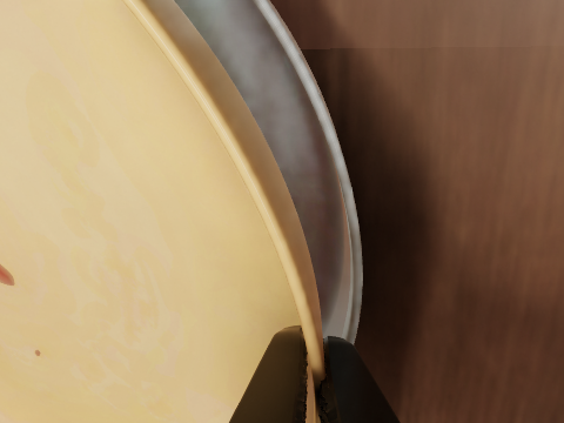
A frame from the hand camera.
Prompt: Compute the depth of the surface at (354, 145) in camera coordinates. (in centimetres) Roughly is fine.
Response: About 12 cm.

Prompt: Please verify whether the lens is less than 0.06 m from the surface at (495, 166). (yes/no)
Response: No

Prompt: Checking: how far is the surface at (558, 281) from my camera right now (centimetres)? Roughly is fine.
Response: Close to 12 cm.

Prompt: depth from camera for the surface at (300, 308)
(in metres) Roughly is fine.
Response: Roughly 0.07 m from the viewpoint.

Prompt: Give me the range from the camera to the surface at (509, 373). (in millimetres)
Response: The surface at (509, 373) sits about 135 mm away.

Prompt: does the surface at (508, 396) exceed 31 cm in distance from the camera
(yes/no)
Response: No

